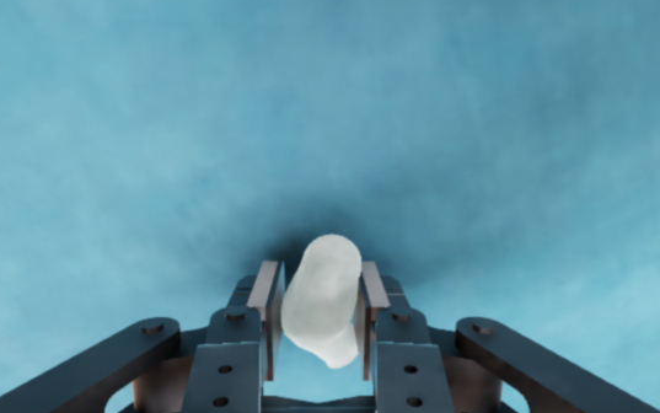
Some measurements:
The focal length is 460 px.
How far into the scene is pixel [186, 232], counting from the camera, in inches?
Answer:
Approximately 6.0 inches.
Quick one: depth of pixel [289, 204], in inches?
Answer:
About 5.8 inches from the camera.
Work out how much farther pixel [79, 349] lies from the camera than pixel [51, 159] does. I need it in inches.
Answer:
1.5 inches more distance.
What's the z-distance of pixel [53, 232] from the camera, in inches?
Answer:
That's 5.9 inches.
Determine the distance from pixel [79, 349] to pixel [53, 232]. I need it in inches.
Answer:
About 2.1 inches.
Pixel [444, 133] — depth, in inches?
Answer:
Looks like 5.5 inches.
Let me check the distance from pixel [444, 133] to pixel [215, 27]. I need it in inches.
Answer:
Best guess: 2.8 inches.
